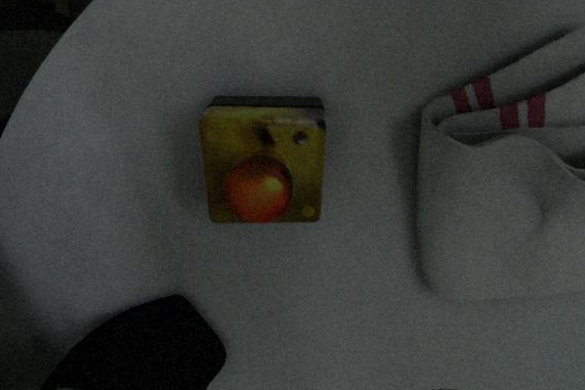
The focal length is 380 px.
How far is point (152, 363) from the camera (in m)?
0.33
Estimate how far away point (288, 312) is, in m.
0.35
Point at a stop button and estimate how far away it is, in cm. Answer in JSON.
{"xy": [263, 170], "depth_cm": 19.5}
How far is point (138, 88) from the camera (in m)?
0.26
